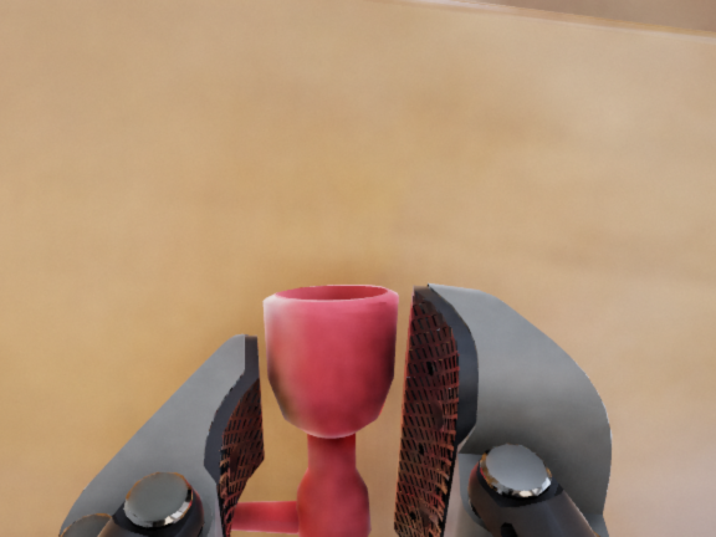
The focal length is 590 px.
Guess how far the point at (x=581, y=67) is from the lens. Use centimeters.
16.3 centimeters.

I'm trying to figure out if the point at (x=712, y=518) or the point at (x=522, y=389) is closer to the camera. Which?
The point at (x=522, y=389).

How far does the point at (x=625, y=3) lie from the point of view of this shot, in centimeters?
19.1 centimeters.

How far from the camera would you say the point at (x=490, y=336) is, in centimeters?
8.3 centimeters.

